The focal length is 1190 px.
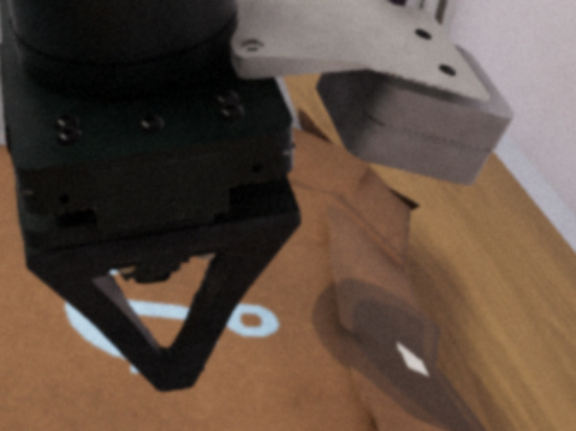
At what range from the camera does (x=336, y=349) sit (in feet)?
1.659

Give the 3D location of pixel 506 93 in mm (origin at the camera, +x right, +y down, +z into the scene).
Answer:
(184, -103, 1009)

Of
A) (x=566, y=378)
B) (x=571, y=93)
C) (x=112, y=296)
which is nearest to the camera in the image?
(x=112, y=296)

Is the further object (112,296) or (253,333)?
(253,333)

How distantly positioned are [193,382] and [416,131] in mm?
101

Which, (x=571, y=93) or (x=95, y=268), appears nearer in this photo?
(x=95, y=268)

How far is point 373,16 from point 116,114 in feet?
0.274

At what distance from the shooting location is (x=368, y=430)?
1.499 ft

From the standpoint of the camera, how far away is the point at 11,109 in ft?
0.931

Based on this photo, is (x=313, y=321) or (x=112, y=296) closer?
(x=112, y=296)

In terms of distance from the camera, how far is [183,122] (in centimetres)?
27.7

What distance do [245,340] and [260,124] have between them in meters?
0.240

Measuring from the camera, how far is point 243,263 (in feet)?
1.004

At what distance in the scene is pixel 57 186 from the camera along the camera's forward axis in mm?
267

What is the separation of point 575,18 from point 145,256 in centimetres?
68.4

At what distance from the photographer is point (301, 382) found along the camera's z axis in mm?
481

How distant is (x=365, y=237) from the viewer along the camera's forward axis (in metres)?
0.632

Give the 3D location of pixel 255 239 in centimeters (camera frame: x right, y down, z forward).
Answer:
(-0.8, 0.6, 29.6)

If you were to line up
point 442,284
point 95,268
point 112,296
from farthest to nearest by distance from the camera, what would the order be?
point 442,284 > point 112,296 > point 95,268

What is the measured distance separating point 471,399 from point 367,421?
0.668 feet

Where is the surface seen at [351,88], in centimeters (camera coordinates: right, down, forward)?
(1.7, -3.3, 31.4)

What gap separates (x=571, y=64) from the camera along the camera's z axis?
0.910 m

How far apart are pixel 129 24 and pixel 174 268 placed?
0.412ft
